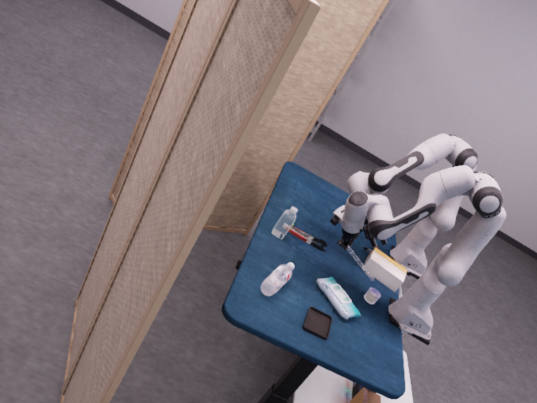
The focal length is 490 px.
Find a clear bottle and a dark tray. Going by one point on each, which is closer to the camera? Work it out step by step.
Clear bottle: pixel (282, 227), depth: about 209.4 cm
Dark tray: pixel (313, 318), depth: about 183.7 cm
Compare the depths: 183.7 < 209.4
Answer: dark tray
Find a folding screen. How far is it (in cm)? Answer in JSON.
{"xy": [205, 141], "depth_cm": 99.7}
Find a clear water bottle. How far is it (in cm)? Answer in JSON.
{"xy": [283, 273], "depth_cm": 183.8}
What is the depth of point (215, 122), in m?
0.96
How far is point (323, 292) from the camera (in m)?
2.00
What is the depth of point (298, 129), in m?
2.87
